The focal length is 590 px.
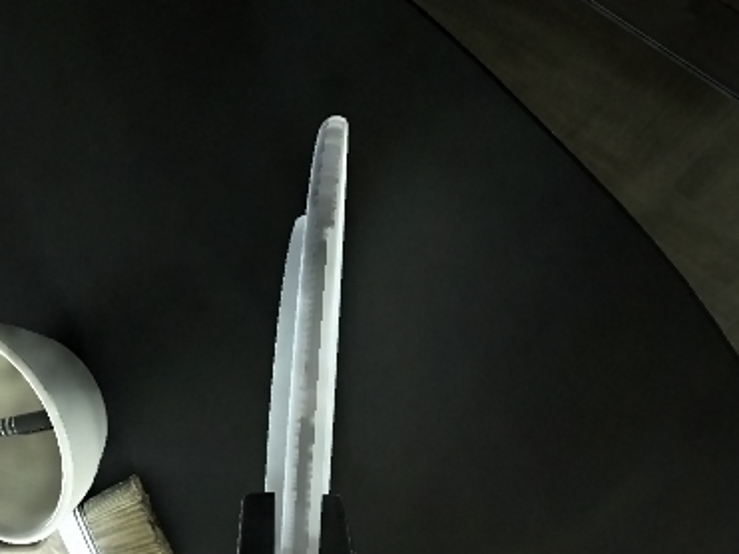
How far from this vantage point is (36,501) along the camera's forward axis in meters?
0.329

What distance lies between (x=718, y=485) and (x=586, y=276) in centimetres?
9.9

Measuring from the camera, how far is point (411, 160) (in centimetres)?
26.8

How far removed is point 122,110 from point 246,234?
0.095m

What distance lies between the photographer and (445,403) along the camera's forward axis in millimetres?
281

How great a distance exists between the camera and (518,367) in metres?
0.268

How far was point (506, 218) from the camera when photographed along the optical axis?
0.260 meters

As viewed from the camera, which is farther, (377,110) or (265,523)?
(377,110)

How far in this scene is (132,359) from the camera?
333 millimetres

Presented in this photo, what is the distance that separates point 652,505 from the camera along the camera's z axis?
26.1 cm

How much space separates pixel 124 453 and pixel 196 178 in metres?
0.182

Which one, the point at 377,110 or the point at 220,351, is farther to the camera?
the point at 220,351

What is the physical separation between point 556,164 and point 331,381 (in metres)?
0.133

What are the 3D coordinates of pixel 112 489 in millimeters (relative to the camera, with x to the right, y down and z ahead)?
(-163, 135, 342)

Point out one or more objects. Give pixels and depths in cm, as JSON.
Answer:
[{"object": "white plate", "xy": [301, 327], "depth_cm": 11.0}, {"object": "paint brush", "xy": [112, 527], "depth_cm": 34.2}]

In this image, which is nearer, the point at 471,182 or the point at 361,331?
the point at 471,182

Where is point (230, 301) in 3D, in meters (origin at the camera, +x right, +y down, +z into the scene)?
(-0.074, 0.013, 0.306)

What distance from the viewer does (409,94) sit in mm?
264
